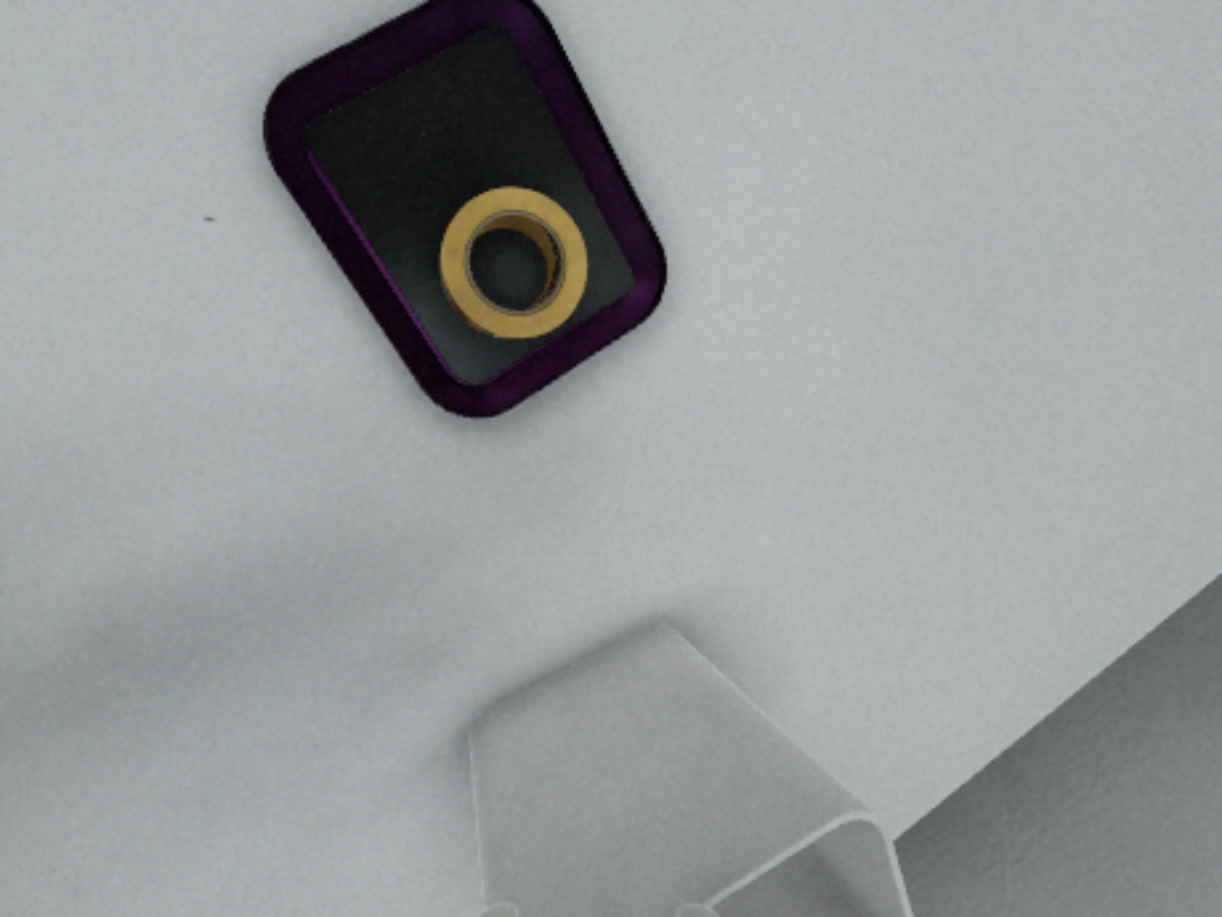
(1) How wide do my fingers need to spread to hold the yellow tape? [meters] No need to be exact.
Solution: Somewhere near 0.04 metres.
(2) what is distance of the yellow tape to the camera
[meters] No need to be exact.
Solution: It's about 0.17 metres away.
